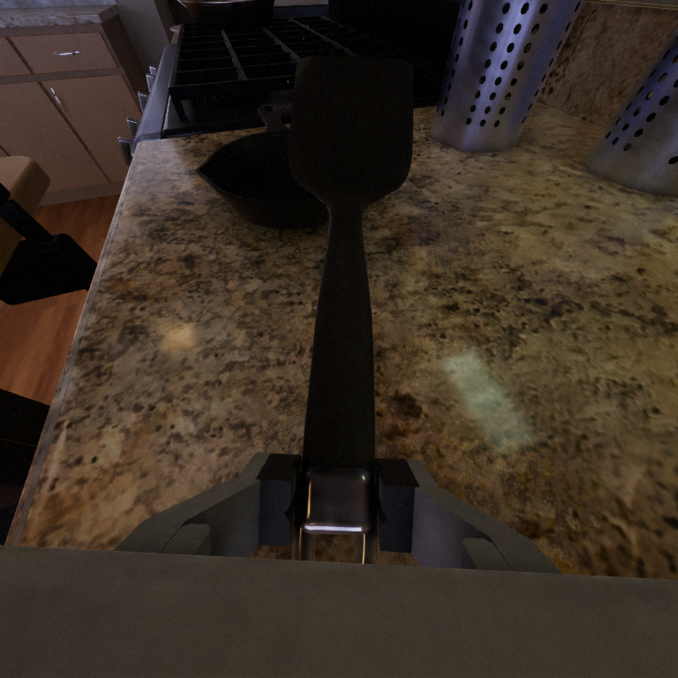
- does the camera sit more than 0.1 meters from the black spatula near (x=354, y=131)
[A] Yes [B] No
- [A]
- What's the camera's distance to the silver utensil holder near (x=476, y=129)?
[A] 0.300 meters [B] 0.481 meters [C] 0.188 meters [D] 0.117 meters
- [A]
- How far away does the spot at (x=301, y=228) sit from the point where this was shot?
[A] 0.071 meters [B] 0.401 meters [C] 0.126 meters [D] 0.225 meters
- [D]
- I'd like the distance from the camera to the spot at (x=431, y=305).
[A] 0.177 meters [B] 0.120 meters
- [A]
- Please report the distance between the lens and the spot at (x=309, y=300).
[A] 0.098 meters [B] 0.053 meters [C] 0.181 meters
- [C]
- please estimate depth for the spot at (x=233, y=29)
[A] 0.399 meters [B] 0.634 meters [C] 0.251 meters
- [B]
